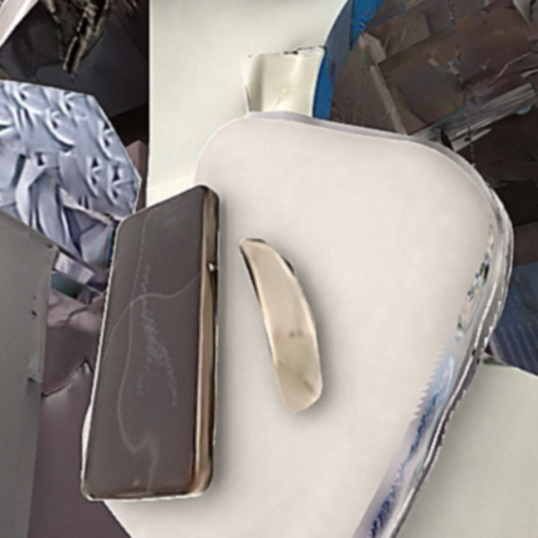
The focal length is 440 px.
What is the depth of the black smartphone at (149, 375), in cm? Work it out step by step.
Physical size ≈ 16.2 cm
Endpoints: (146, 500), (155, 203)
Size in pixels = √((155 − 146)² + (500 − 203)²) = 297 px
Depth = focal length × physical size ÷ size in pixels = 440 × 16.2 ÷ 297 = 24.0 cm
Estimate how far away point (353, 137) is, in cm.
24.0
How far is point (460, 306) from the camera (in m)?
0.194
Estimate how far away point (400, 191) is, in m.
0.207
